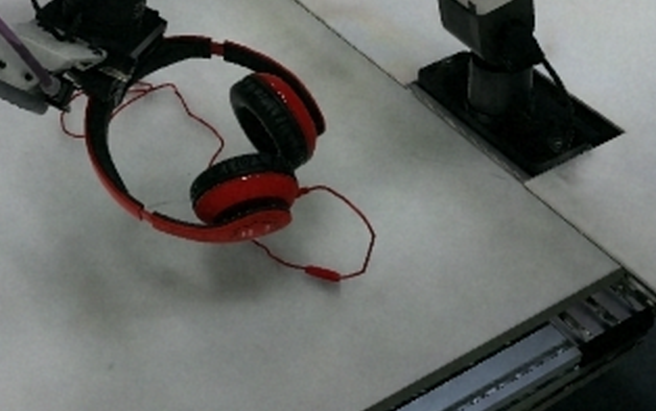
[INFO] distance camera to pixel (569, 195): 94.3 cm
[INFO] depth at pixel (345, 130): 105.8 cm
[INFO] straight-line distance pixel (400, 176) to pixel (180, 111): 26.2 cm
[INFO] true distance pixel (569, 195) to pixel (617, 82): 19.4 cm
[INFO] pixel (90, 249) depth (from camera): 94.7 cm
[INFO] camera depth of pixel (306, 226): 95.1 cm
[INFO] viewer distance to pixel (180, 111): 110.2 cm
